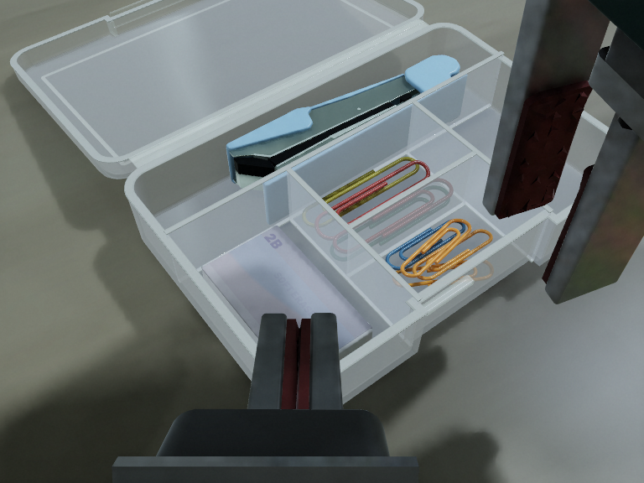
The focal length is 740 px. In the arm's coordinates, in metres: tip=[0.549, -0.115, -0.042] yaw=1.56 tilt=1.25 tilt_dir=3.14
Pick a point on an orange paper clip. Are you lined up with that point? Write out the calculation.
Orange paper clip: pixel (432, 240)
Going straight down, the gripper lands at: (304, 442)
Offset right in the picture: about 0.040 m
Offset up in the picture: about 0.065 m
Picture right, in the arm's axes = (cos(yaw), sin(yaw)) = (cos(1.56), sin(1.56)) = (0.011, 1.000)
Picture up, in the arm's axes = (-sin(yaw), cos(yaw)) = (-1.000, 0.011)
Move = offset right * picture right + offset up * picture up = 0.040 * (0.011, 1.000) + 0.065 * (-1.000, 0.011) = (-0.065, 0.041) m
Goal = tip + move = (0.549, -0.115) + (-0.065, 0.041) = (0.484, -0.074) m
Distance to move = sqrt((-0.065)^2 + 0.041^2) = 0.077 m
Lined up (within 0.02 m)? 0.077 >= 0.02, so no
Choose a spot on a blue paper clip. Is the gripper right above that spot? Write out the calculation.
Blue paper clip: pixel (404, 247)
Going straight down, the gripper lands at: (304, 442)
Offset right in the picture: about 0.031 m
Offset up in the picture: about 0.064 m
Picture right, in the arm's axes = (cos(yaw), sin(yaw)) = (cos(1.56), sin(1.56)) = (0.011, 1.000)
Picture up, in the arm's axes = (-sin(yaw), cos(yaw)) = (-1.000, 0.011)
Move = offset right * picture right + offset up * picture up = 0.031 * (0.011, 1.000) + 0.064 * (-1.000, 0.011) = (-0.064, 0.032) m
Goal = tip + move = (0.549, -0.115) + (-0.064, 0.032) = (0.485, -0.083) m
Distance to move = sqrt((-0.064)^2 + 0.032^2) = 0.072 m
Lined up (within 0.02 m)? 0.072 >= 0.02, so no
